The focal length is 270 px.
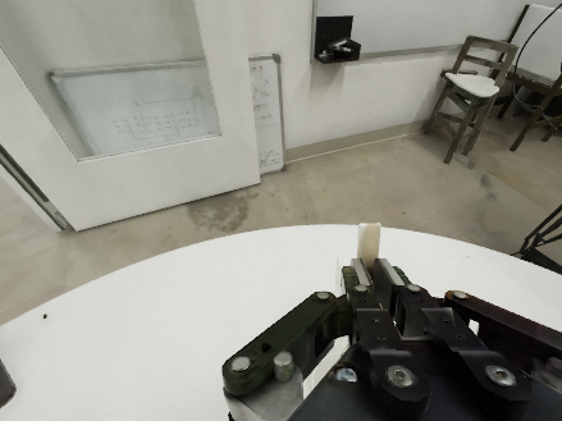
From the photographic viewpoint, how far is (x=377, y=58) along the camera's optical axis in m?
1.578

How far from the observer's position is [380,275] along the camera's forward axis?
0.466ft

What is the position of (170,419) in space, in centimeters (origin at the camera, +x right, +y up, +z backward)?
(-8.0, -15.9, -19.5)

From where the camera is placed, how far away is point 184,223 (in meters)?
1.393

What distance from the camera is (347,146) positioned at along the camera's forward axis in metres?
1.896

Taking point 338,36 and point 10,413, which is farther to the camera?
point 338,36

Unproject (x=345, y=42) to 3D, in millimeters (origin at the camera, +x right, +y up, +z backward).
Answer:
(347, 817, -1422)

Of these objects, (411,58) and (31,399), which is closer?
(31,399)

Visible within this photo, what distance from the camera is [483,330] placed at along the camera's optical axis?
0.092 metres

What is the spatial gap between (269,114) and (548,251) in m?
1.591

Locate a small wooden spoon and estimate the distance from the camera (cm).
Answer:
(365, 252), 15.5 cm

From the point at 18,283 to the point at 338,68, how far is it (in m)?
1.761

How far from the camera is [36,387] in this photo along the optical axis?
0.720 feet

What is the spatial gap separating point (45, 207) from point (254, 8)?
4.027ft

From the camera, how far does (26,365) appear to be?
0.233 m

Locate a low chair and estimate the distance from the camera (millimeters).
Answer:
[467,88], 1558 millimeters

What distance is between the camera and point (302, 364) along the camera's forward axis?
97mm

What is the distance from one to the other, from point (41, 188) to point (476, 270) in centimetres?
149.2
